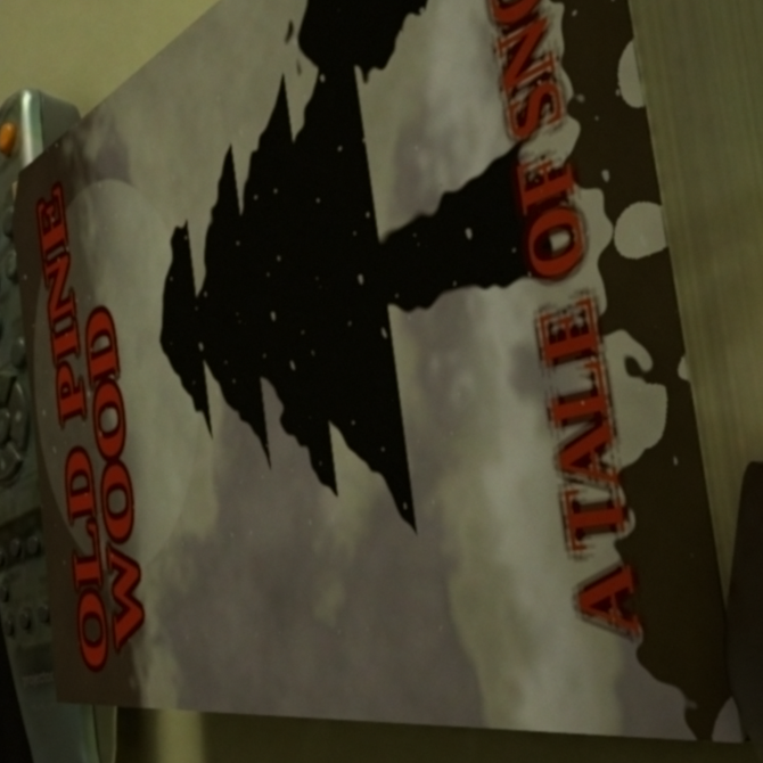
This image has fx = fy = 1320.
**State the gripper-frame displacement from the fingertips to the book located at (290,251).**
Left by 9 mm, up by 5 mm, forward by 70 mm.

